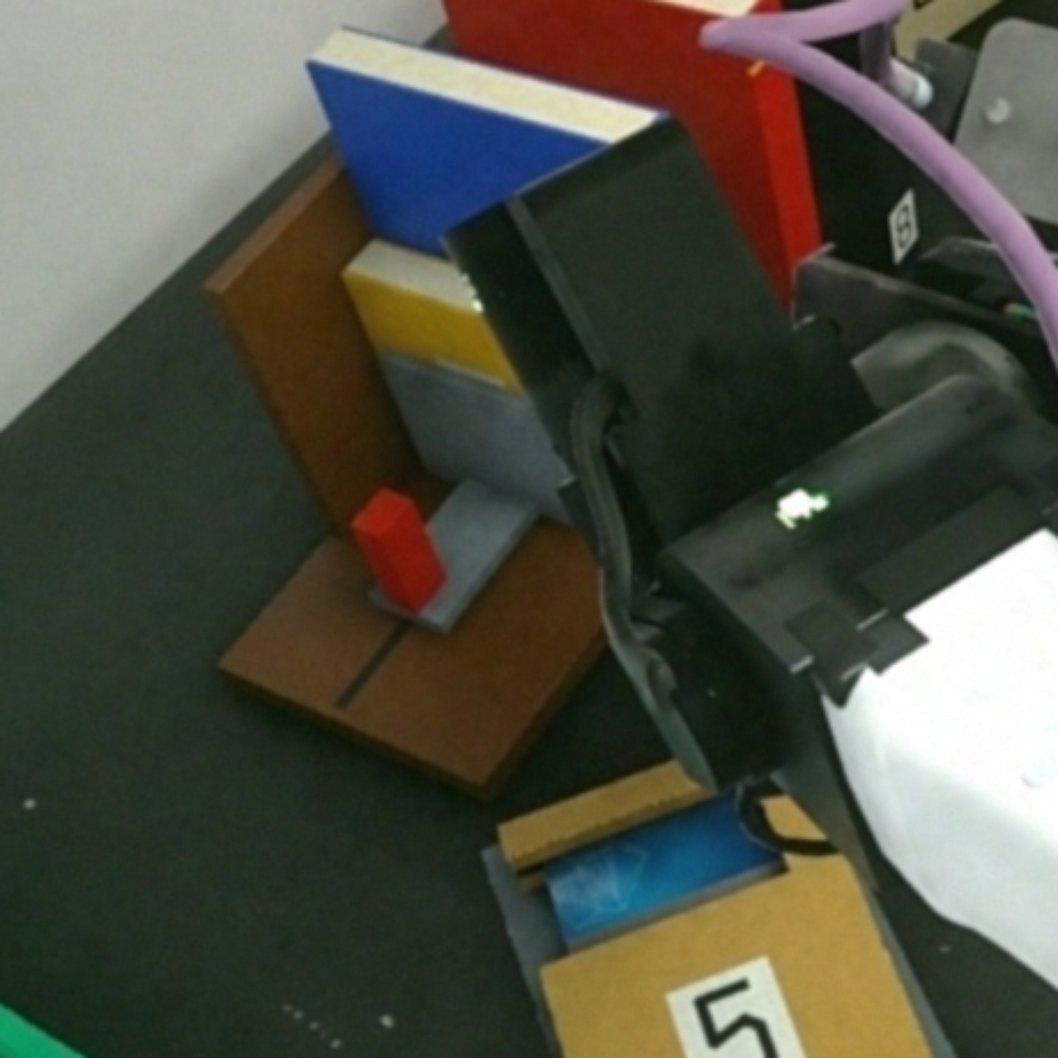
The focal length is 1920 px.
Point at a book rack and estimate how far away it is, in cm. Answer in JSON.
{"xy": [493, 629], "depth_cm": 82.4}
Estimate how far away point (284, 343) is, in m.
0.789
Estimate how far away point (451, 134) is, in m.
0.731
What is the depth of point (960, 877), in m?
0.304
